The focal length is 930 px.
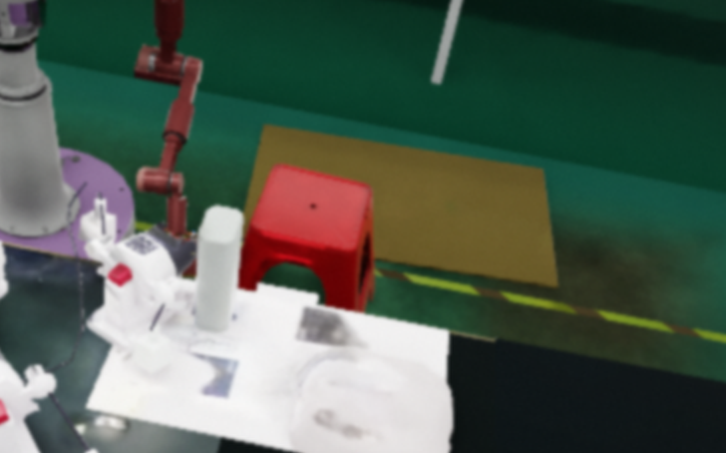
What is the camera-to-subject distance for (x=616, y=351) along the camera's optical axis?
2997mm

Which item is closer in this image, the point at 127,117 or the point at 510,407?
the point at 510,407

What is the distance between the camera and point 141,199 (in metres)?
3.170

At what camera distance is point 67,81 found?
359.0 centimetres

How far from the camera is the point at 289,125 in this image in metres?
3.605

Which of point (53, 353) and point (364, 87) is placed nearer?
point (53, 353)

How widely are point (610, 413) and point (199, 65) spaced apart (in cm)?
132.3

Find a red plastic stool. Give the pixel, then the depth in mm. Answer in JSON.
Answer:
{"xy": [329, 221], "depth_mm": 2536}

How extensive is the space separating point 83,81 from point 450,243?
157.2 cm

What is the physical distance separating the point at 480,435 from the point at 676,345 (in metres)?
1.554

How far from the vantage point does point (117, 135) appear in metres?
3.399

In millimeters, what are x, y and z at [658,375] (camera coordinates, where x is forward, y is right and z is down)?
(1919, 613, 310)

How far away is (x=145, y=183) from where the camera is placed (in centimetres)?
218.4

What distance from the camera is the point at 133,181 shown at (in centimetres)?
323.0

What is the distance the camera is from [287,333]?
1844mm

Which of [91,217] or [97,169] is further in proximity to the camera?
[97,169]

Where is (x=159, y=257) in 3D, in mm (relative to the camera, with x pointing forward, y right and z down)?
(1709, -378, 58)

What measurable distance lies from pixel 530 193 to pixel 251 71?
1.249 meters
